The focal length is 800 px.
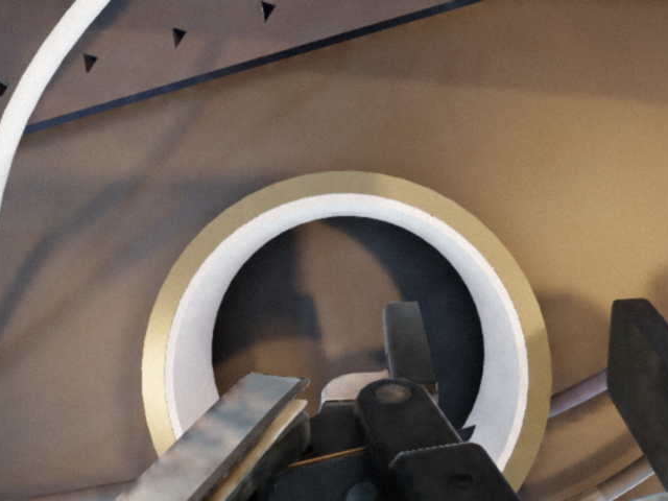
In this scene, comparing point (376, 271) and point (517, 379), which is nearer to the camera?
point (517, 379)

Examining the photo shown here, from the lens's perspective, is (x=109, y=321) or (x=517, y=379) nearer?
(x=517, y=379)

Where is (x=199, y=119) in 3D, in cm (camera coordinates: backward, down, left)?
(-22.6, -3.7, 3.8)

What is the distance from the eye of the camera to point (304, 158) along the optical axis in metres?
0.225

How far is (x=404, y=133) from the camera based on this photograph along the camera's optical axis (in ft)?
0.735

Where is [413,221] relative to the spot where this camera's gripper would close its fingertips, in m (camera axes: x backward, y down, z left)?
(-0.019, -0.025, 0.019)

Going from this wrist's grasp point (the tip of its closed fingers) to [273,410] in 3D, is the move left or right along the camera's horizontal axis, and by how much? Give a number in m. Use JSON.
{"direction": "left", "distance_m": 0.046}

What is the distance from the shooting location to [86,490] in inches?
8.31

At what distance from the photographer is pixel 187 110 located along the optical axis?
0.226 m

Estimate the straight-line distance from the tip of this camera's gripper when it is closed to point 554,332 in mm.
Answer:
57

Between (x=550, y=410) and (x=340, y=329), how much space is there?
6.0cm

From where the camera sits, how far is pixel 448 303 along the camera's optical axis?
8.77 inches

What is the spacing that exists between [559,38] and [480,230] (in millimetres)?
79

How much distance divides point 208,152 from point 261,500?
128mm

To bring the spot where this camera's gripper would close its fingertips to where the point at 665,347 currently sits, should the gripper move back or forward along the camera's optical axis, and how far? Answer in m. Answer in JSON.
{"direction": "back", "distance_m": 0.029}

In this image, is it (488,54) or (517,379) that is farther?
(488,54)

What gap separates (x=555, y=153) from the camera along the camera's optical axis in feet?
0.731

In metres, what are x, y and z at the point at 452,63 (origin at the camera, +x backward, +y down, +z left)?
(-0.224, -0.052, -0.033)

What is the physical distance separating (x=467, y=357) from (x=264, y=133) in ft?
0.277

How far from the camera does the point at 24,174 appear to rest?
22.7 cm

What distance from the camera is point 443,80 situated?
0.224m

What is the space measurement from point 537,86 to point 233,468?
0.517 feet

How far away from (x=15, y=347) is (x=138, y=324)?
36mm

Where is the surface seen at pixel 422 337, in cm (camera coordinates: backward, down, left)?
(-14.7, 1.6, -1.6)

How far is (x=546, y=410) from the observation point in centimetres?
17.4
